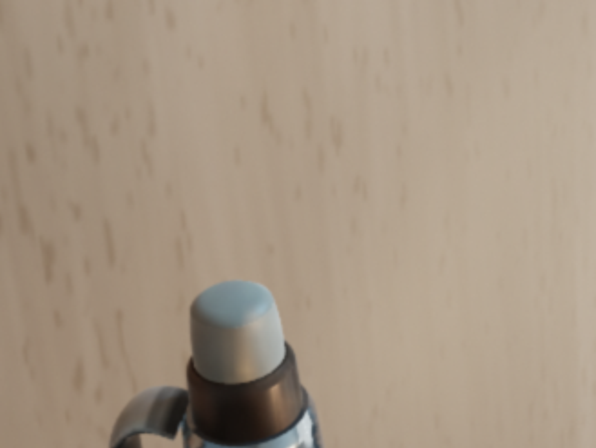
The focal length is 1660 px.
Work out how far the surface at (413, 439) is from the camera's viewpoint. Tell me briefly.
28.6 cm.
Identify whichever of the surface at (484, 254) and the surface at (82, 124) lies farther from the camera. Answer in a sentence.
The surface at (484, 254) is farther.
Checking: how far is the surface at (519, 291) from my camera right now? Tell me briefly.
28.6 cm.
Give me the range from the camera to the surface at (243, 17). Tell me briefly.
24.5 cm or so.
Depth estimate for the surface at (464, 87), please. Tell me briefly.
Approximately 26.7 cm.
